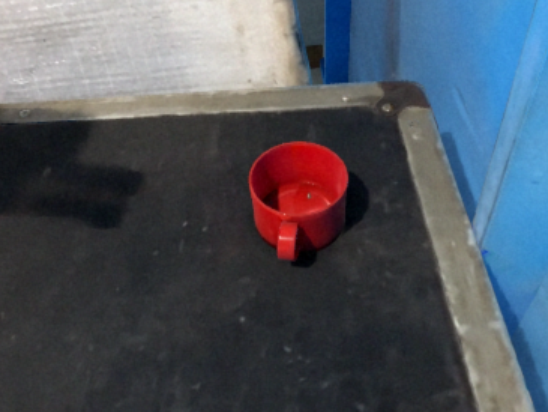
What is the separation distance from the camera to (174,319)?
0.407m

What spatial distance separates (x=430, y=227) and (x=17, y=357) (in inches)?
12.48

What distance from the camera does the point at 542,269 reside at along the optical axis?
462 millimetres

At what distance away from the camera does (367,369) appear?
0.373 meters

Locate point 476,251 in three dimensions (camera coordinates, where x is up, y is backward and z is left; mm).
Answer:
(-35, -423, -157)

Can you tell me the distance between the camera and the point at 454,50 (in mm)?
644

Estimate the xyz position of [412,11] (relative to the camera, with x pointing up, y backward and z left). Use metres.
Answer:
(0.295, -0.822, -0.210)

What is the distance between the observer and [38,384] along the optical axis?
1.259ft

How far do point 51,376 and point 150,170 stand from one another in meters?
0.190

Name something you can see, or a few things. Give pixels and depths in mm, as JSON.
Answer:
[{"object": "red cup", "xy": [301, 215], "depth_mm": 394}]

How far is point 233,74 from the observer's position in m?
0.595

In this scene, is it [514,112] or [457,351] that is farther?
[457,351]

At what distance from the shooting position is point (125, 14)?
56.0 centimetres

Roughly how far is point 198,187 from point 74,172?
11.6cm

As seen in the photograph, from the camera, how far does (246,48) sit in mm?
575

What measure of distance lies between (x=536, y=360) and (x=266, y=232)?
28.8cm
